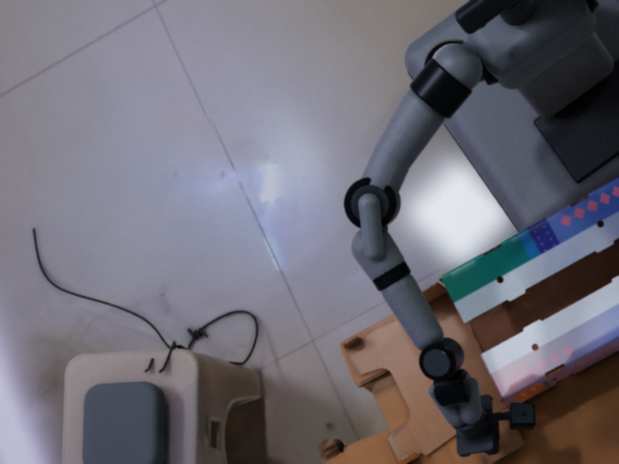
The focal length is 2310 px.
Compute the norm of the vector from the black cable seen at (200, 333) to pixel (182, 284).
Answer:
~0.11 m
depth of the black cable seen at (200, 333)
Answer:
Estimated at 4.58 m.
Pixel (87, 311) vs pixel (597, 398): how much deeper into the scene is the first?
Answer:
0.67 m farther.
Tell me how far into the scene pixel (360, 96) sits, measured from the camera.
Answer:
Around 4.60 m.
